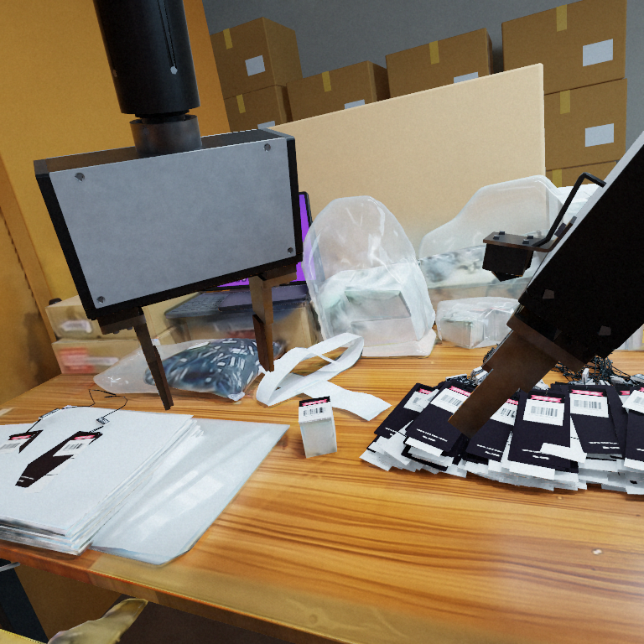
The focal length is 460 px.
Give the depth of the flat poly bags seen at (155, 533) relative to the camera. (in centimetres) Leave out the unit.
45.9
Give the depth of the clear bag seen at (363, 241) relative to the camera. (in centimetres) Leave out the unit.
73.8
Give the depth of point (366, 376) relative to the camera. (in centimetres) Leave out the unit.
72.0
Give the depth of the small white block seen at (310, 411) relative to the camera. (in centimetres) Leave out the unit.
54.3
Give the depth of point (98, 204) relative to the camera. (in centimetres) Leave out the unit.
24.4
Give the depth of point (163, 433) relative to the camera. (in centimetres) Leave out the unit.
59.4
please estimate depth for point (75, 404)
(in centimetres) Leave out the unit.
81.6
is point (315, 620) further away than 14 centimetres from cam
Yes
